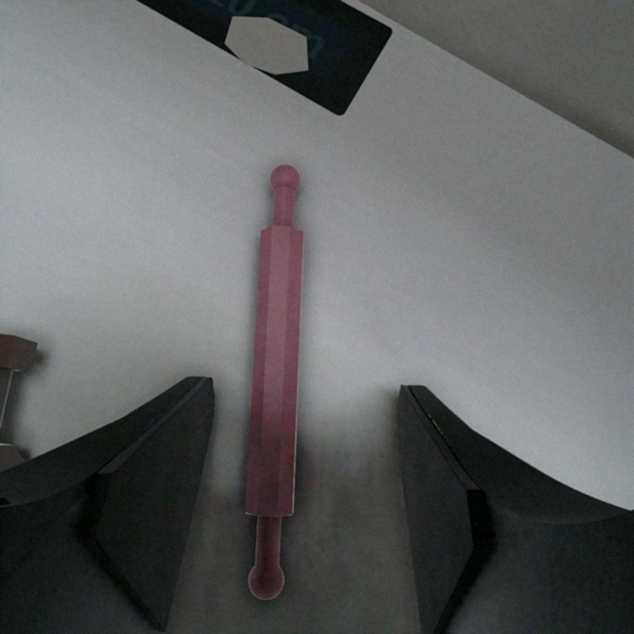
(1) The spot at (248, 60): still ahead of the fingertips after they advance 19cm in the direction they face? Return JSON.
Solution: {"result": false}
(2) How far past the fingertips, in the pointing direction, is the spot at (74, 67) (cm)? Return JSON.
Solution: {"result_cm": 9.4}
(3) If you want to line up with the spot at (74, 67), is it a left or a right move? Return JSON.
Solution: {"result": "left"}
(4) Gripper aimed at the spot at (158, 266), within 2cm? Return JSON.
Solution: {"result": false}
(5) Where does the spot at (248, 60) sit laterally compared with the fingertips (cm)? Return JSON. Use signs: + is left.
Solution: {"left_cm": 2.1}
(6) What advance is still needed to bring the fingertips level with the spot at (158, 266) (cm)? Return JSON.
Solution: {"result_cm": 3.7}
